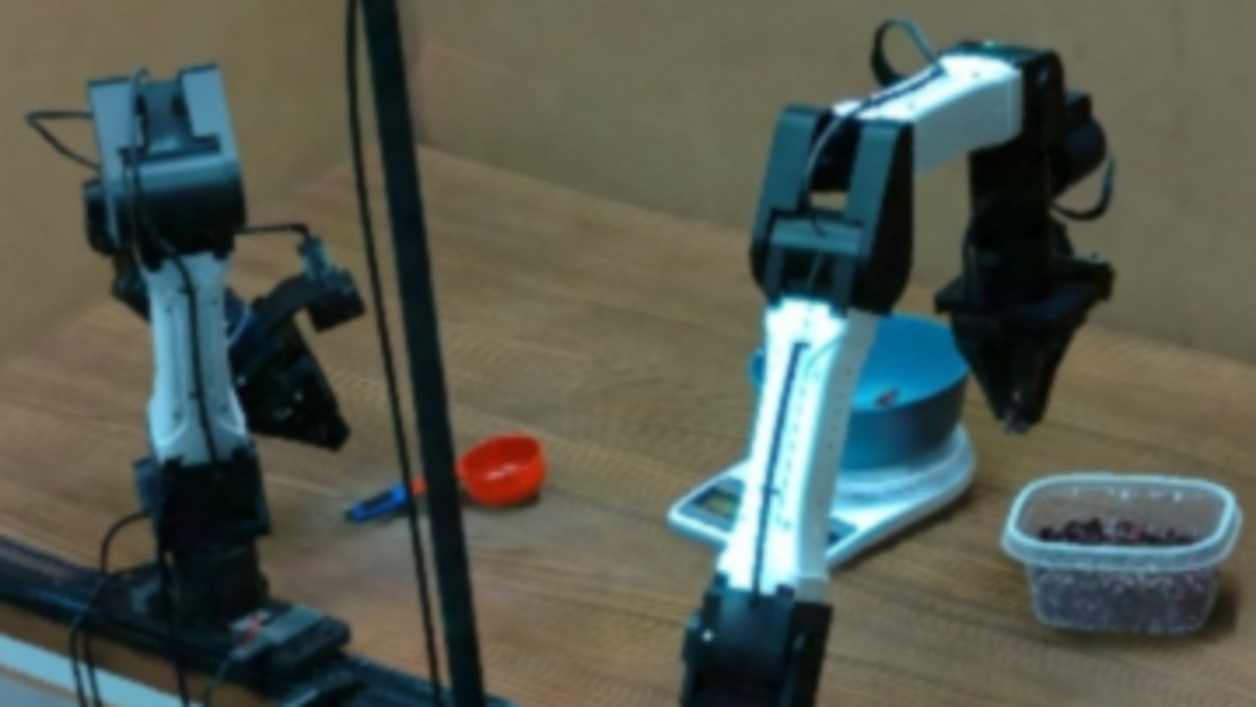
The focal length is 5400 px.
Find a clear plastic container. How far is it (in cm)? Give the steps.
Position in the image: (1191, 502)
Opposite edges: (1007, 553), (1230, 553)
Span in the image = 1230 - 1007 = 223 px
Actual span: about 15.8 cm
Distance = focal length * actual span / span in the image = 5400 * 15.8 / 223 = 382.6 cm
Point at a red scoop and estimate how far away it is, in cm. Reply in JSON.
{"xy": [509, 460], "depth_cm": 414.6}
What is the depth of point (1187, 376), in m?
4.218
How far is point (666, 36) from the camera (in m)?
4.514
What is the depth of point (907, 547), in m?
3.993
